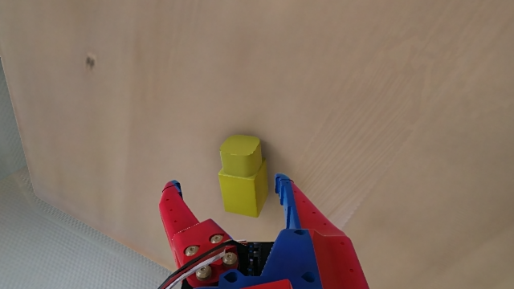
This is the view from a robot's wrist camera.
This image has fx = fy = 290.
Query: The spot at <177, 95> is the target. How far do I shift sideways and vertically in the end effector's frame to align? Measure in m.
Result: left by 0.065 metres and up by 0.030 metres
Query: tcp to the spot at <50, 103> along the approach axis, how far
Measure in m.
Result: roughly 0.129 metres
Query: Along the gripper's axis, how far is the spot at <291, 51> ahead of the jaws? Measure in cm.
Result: roughly 4.1 centimetres
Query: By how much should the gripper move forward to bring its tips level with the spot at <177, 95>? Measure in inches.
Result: roughly 3.0 inches
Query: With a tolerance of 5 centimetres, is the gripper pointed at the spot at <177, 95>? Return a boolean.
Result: false
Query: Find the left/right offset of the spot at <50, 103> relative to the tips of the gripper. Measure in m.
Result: left by 0.213 metres
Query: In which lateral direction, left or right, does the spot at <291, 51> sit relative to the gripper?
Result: right
